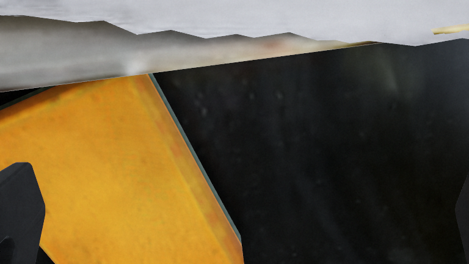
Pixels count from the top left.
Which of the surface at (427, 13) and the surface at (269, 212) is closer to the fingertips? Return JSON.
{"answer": "surface at (427, 13)"}
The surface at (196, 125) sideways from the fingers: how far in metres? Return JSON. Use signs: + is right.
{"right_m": -0.019}
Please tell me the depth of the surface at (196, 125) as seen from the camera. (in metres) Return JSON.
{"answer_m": 0.206}
